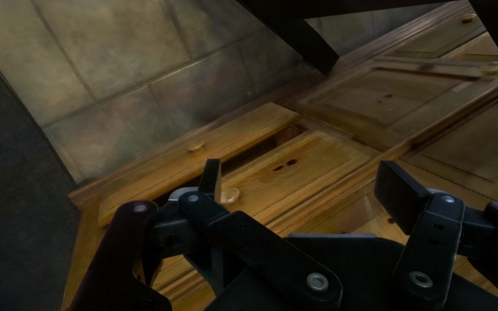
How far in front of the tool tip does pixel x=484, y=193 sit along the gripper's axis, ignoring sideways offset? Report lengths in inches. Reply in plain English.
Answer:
7.6 inches in the pointing direction.
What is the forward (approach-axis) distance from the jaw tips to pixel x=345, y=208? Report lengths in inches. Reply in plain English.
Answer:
It's 9.4 inches.
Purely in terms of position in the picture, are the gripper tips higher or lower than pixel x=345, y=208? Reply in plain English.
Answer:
In the picture, the gripper tips appear higher than pixel x=345, y=208.
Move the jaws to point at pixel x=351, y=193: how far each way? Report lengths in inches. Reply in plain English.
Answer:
6.3 inches right and 7.6 inches down should do it.
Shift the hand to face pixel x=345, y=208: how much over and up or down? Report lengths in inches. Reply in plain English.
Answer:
The move is 5.1 inches right and 7.4 inches down.
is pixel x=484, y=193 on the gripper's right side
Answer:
yes
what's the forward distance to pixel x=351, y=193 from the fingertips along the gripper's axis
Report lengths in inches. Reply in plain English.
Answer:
11.5 inches in the pointing direction.
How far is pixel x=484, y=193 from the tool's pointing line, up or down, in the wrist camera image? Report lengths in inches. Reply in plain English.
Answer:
Around 5.3 inches down, I think.
